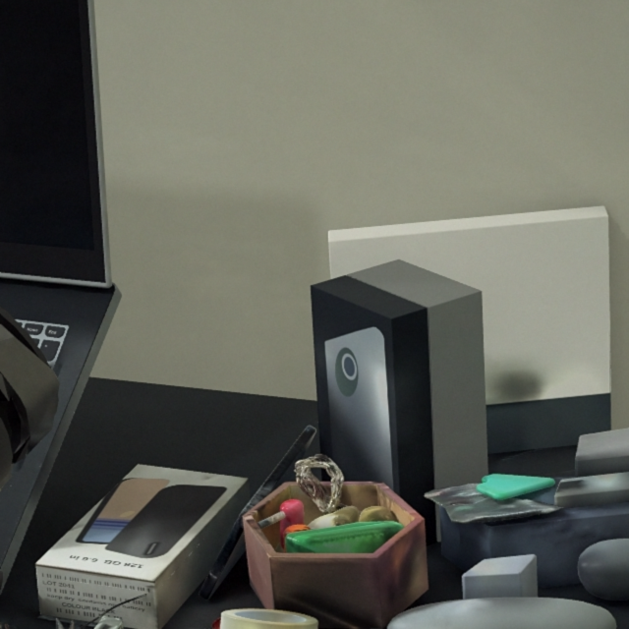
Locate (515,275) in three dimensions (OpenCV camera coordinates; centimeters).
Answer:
(13.9, -2.7, 171.0)

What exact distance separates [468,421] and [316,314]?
0.12 meters

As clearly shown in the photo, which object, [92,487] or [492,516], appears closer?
[492,516]

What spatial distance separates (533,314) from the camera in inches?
67.77

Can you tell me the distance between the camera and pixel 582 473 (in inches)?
62.06

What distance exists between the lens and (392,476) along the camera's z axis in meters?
1.59

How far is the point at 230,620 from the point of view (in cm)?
144.0

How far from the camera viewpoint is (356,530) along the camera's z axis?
1.51m

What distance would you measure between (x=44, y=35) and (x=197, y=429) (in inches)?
14.27

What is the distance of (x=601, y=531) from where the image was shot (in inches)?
60.80

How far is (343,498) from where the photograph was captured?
1573 millimetres

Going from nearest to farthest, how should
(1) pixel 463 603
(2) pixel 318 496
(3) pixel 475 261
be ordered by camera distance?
1. (1) pixel 463 603
2. (2) pixel 318 496
3. (3) pixel 475 261

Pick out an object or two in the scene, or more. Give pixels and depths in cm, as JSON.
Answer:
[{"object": "mint green wedge", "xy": [499, 491], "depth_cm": 154.8}, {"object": "upright box", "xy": [466, 378], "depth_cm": 160.1}]

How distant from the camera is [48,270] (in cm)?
164.9

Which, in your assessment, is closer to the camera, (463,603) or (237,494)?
(463,603)

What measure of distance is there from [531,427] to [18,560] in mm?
378

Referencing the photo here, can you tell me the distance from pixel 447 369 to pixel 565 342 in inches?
6.65

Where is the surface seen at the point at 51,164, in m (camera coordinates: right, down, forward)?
(-0.173, -0.099, 1.623)
